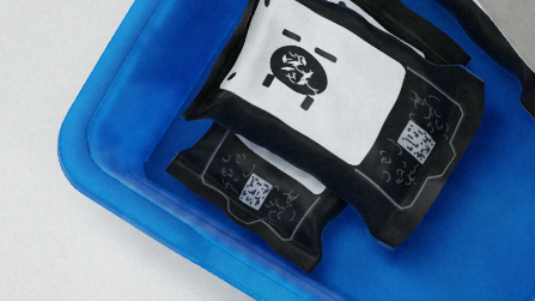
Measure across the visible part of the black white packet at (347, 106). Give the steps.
Physical span ~ 11.5 cm
Edges: (233, 33), (451, 173)
Apparent span = sqrt((451 - 233)**2 + (173 - 33)**2) = 259 px
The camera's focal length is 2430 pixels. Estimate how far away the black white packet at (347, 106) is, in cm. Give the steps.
Distance from the camera = focal length * physical span / apparent span = 2430 * 11.5 / 259 = 107.9 cm
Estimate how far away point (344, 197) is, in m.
1.081
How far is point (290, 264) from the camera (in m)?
1.113
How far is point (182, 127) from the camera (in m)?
1.133
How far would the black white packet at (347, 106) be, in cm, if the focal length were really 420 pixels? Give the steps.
Distance from the camera = focal length * physical span / apparent span = 420 * 11.5 / 259 = 18.6 cm
